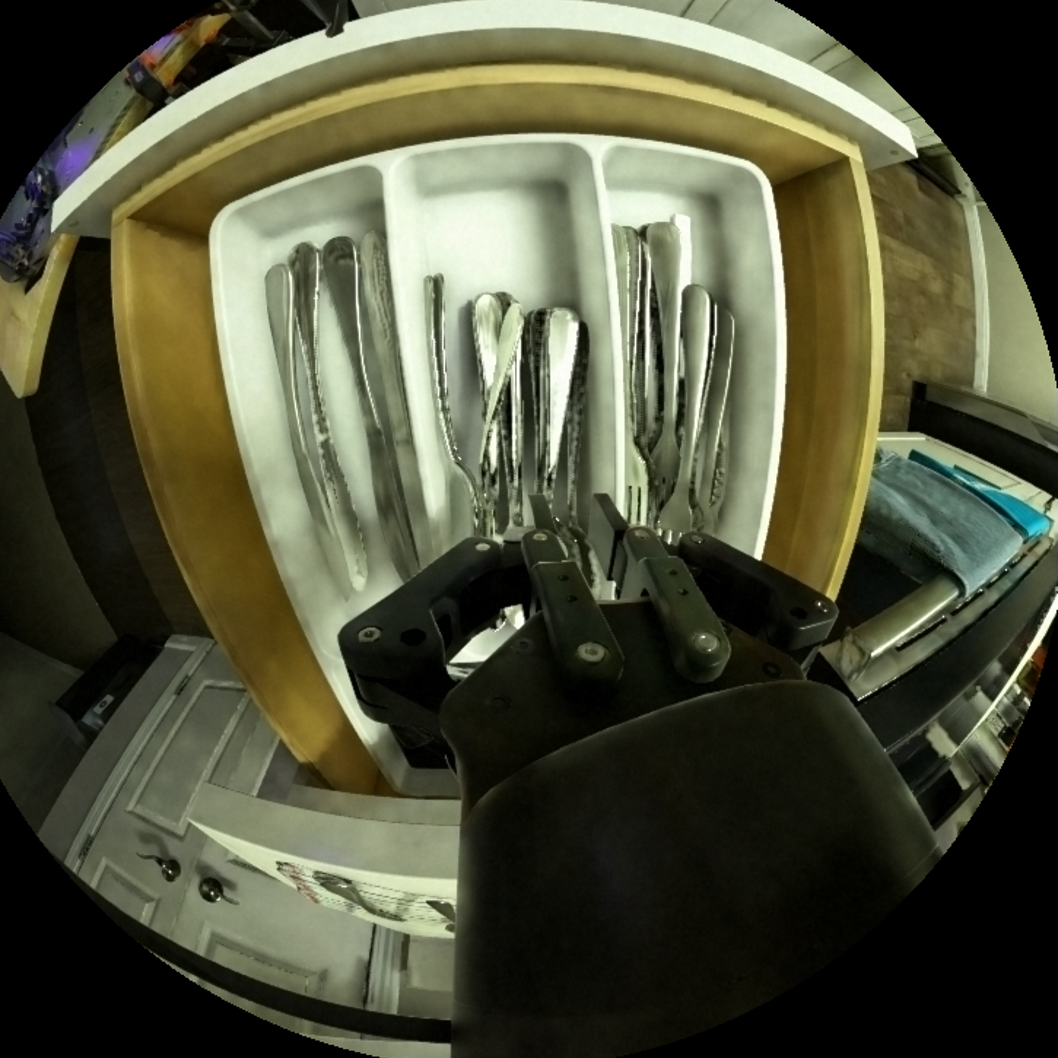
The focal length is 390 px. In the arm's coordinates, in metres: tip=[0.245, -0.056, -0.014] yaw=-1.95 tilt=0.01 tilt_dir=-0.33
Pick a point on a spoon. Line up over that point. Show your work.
Spoon: pixel (566, 329)
Where the gripper would land: (550, 471)
Offset right in the picture: about 0.004 m
Offset up in the picture: about 0.080 m
Picture right, in the arm's axes = (cos(yaw), sin(yaw)) = (cos(-1.95), sin(-1.95)) = (-0.370, -0.929)
Picture up, in the arm's axes = (-sin(yaw), cos(yaw)) = (0.929, -0.370)
Move = offset right * picture right + offset up * picture up = 0.004 * (-0.370, -0.929) + 0.080 * (0.929, -0.370) = (0.073, -0.033) m
Target = tip + move = (0.245, -0.056) + (0.073, -0.033) = (0.318, -0.089) m
Distance to move = sqrt(0.073^2 + (-0.033)^2) = 0.080 m
Lined up already (within 0.02 m)? 0.080 >= 0.02, so no
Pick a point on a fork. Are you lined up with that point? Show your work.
Fork: pixel (714, 432)
Where the gripper would land: (550, 471)
Offset right in the picture: about 0.093 m
Offset up in the picture: about 0.031 m
Picture right, in the arm's axes = (cos(yaw), sin(yaw)) = (cos(-1.95), sin(-1.95)) = (-0.370, -0.929)
Picture up, in the arm's axes = (-sin(yaw), cos(yaw)) = (0.929, -0.370)
Move = offset right * picture right + offset up * picture up = 0.093 * (-0.370, -0.929) + 0.031 * (0.929, -0.370) = (-0.006, -0.098) m
Target = tip + move = (0.245, -0.056) + (-0.006, -0.098) = (0.239, -0.154) m
Distance to move = sqrt((-0.006)^2 + (-0.098)^2) = 0.098 m
Lined up (within 0.02 m)? 0.098 >= 0.02, so no
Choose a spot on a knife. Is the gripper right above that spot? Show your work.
Knife: pixel (277, 277)
Where the gripper would land: (550, 471)
Offset right in the picture: about -0.152 m
Offset up in the picture: about 0.118 m
Picture right, in the arm's axes = (cos(yaw), sin(yaw)) = (cos(-1.95), sin(-1.95)) = (-0.370, -0.929)
Picture up, in the arm's axes = (-sin(yaw), cos(yaw)) = (0.929, -0.370)
Move = offset right * picture right + offset up * picture up = -0.152 * (-0.370, -0.929) + 0.118 * (0.929, -0.370) = (0.166, 0.098) m
Target = tip + move = (0.245, -0.056) + (0.166, 0.098) = (0.411, 0.042) m
Distance to move = sqrt(0.166^2 + 0.098^2) = 0.193 m
Lined up (within 0.02 m)? 0.193 >= 0.02, so no
